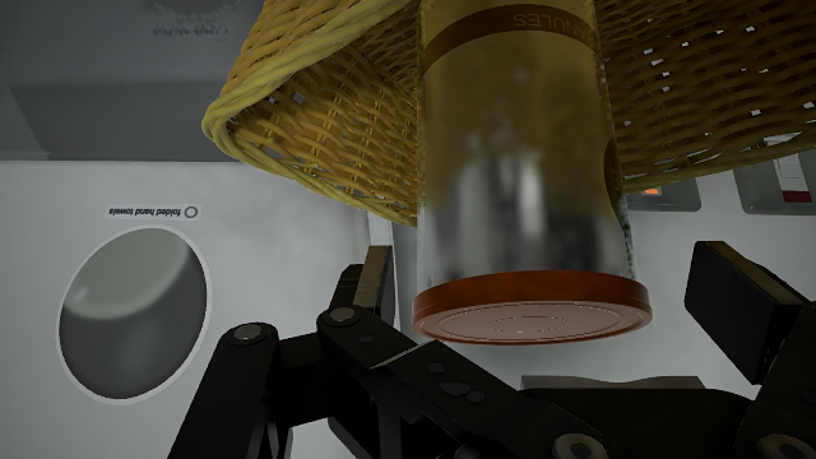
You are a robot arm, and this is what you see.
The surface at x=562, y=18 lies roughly 3 in from the fingertips.
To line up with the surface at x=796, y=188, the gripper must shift right.
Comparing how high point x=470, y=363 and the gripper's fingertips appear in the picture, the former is lower.
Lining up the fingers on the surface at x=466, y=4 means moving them 1 in to the left and 3 in up.
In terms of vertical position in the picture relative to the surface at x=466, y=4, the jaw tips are further down.
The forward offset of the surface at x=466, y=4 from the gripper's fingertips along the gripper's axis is 2 in.
